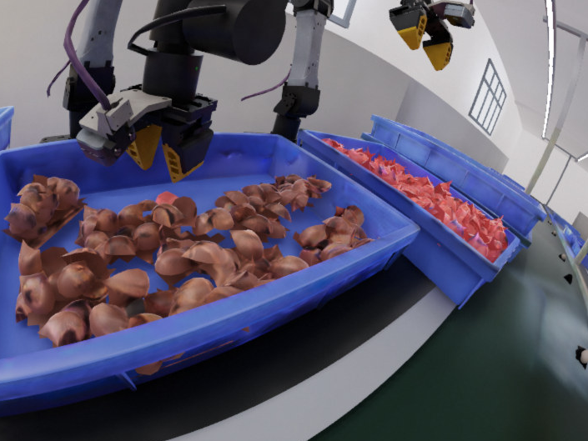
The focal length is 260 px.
Prompt: Quick one: the point at x=423, y=287 or the point at x=68, y=149, which is farther out from the camera?
Response: In this photo, of the point at x=68, y=149 and the point at x=423, y=287, the more distant one is the point at x=423, y=287.

Prompt: Quick one: the point at x=404, y=408 or the point at x=112, y=198, which is farther out from the camera?
Response: In this photo, of the point at x=112, y=198 and the point at x=404, y=408, the more distant one is the point at x=112, y=198.

Prompt: Quick one: the point at x=281, y=300 or the point at x=18, y=152, which is farther out from the camera?
Response: In this photo, of the point at x=18, y=152 and the point at x=281, y=300, the more distant one is the point at x=18, y=152.

Prompt: What distance is the point at x=331, y=192 from the camera at (cm)?
Response: In camera coordinates, the point at x=331, y=192 has a depth of 34.9 cm.

Prompt: Estimate the true distance between the point at x=68, y=149 and the point at x=423, y=287. Report lengths in cm.
Response: Straight-line distance, the point at x=68, y=149 to the point at x=423, y=287: 46.7 cm.

